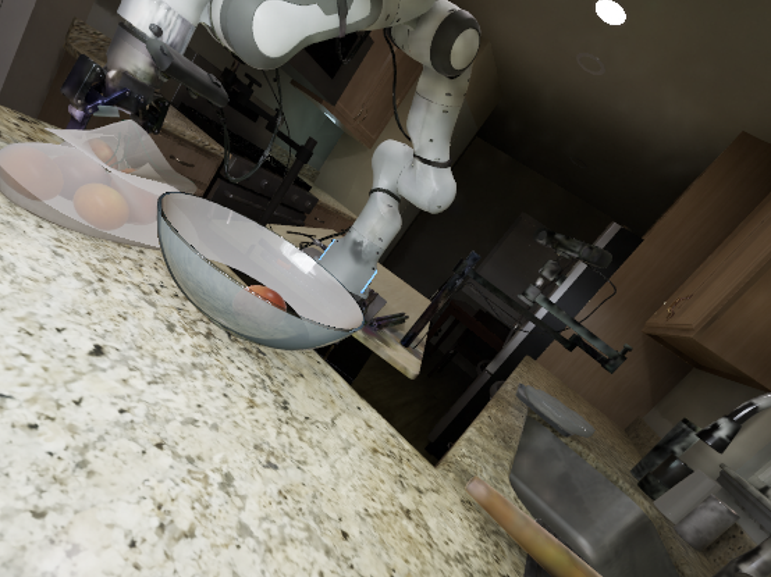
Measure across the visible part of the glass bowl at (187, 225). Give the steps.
True span ≈ 23.4 cm
Edge pixels: (157, 220), (339, 341)
Span in pixels = √((339 − 157)² + (341 − 220)²) = 219 px
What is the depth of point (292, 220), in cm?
246.2
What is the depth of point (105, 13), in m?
1.791
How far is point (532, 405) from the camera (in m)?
1.256
